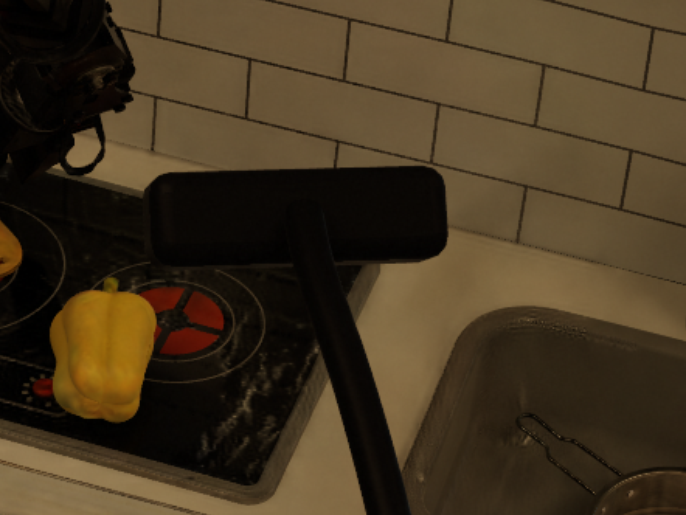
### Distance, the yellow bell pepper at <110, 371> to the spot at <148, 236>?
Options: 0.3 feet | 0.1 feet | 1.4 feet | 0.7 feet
1.4 feet

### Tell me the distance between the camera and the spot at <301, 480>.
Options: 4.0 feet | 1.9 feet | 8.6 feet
4.0 feet

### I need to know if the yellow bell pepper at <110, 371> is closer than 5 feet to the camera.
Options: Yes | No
Yes

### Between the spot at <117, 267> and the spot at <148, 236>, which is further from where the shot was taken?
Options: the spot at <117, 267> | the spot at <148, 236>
the spot at <117, 267>

